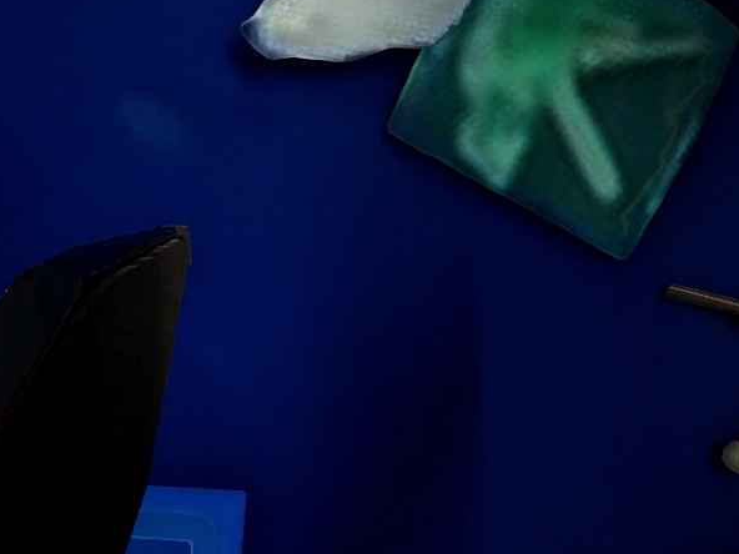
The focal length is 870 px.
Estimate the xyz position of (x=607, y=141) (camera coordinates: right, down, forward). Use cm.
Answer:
(4.7, -2.7, 17.2)

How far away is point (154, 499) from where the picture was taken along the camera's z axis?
0.15 m

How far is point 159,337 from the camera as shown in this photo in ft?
0.32

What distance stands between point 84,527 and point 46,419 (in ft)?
0.04

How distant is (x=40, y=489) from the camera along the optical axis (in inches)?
2.65

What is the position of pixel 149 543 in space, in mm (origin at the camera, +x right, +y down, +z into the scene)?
(-44, 53, 171)

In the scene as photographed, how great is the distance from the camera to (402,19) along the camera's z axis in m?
0.17

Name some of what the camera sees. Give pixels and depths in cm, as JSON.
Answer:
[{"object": "green small packet", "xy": [509, 87], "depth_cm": 17.4}]

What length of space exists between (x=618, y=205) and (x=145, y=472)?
113 millimetres

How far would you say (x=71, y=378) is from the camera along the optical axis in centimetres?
7.3

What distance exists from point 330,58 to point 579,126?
5.1 cm

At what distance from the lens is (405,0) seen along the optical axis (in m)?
0.17

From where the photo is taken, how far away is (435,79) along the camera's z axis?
0.17 m

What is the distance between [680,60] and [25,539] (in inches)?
6.02

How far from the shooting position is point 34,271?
8.0cm
